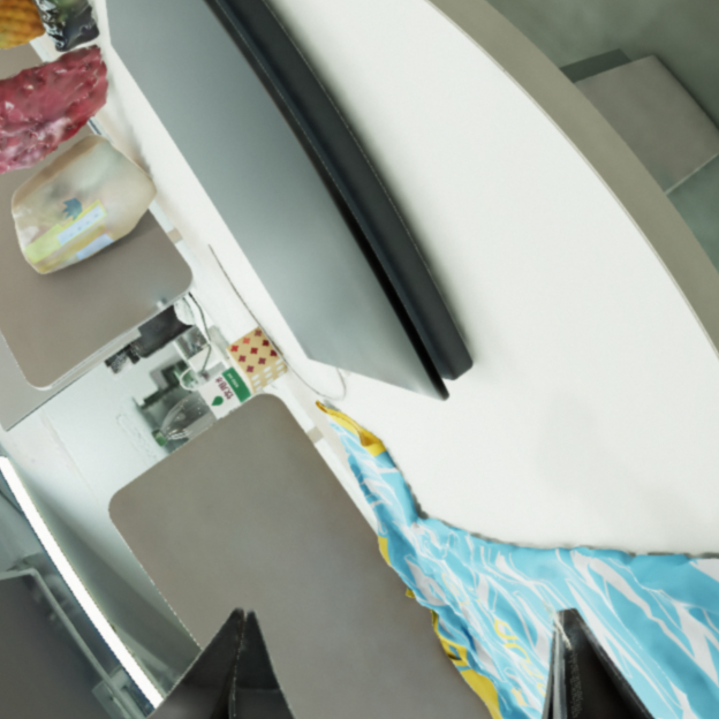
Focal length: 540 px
the dark snack bag @ 70,28 camera range = 463mm
the pineapple @ 1,22 distance from viewpoint = 450mm
nearer the camera, the plastic bottle @ 233,391 or the spot at 708,685 = the spot at 708,685
viewer distance to the spot at 402,44 = 188mm
